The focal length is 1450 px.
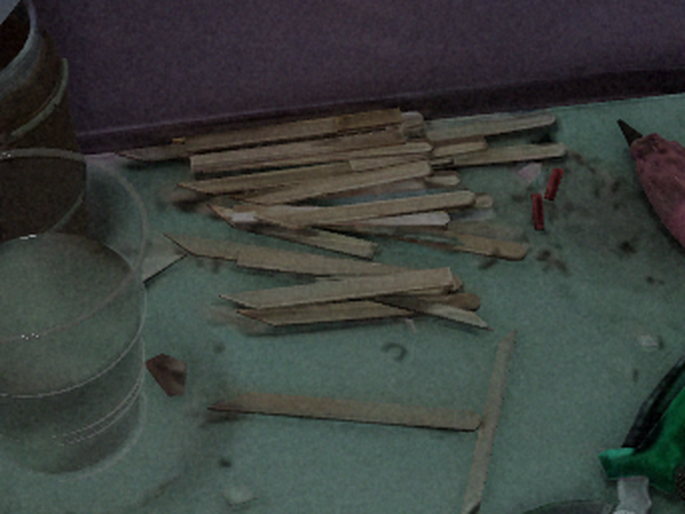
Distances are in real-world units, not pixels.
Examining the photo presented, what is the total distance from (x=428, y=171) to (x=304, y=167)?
0.062 m

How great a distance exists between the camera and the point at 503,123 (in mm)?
743

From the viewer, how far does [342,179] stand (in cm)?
71.1

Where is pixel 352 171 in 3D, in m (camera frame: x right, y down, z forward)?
(0.005, -0.043, 0.718)

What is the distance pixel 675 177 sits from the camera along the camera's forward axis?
2.223ft

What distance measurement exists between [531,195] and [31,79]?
0.250m

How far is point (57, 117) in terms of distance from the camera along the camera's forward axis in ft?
2.044

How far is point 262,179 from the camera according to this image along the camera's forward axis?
2.351ft

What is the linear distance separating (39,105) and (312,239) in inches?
5.92

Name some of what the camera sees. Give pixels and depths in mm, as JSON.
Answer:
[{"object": "wooden craft stick", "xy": [250, 258], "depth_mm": 682}]

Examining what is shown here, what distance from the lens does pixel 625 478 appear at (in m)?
0.595

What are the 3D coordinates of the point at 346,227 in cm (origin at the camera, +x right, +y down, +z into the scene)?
(0.2, -1.4, 69.2)

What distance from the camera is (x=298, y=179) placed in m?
0.716

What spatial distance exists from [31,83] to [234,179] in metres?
0.141

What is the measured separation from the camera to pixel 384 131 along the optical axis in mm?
730
